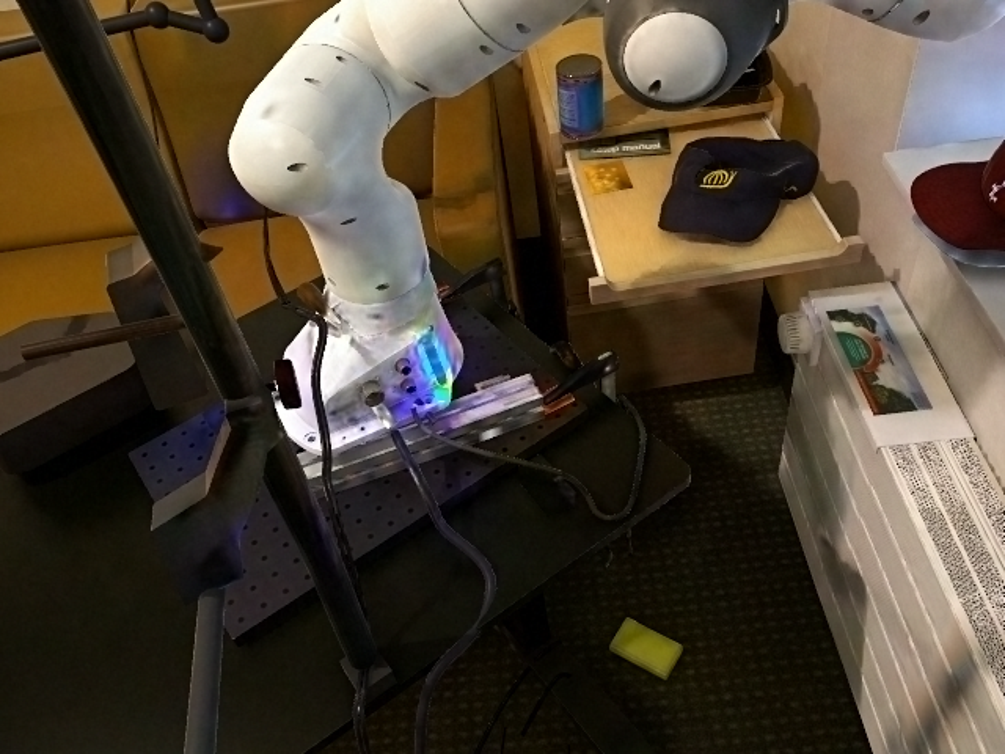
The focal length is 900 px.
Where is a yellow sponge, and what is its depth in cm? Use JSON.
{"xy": [633, 643], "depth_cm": 162.7}
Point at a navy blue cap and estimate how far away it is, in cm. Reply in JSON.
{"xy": [748, 172], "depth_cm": 132.3}
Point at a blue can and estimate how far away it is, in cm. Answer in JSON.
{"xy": [573, 84], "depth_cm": 141.9}
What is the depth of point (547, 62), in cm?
168.8
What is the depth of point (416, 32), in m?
0.68
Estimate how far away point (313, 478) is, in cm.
97.2
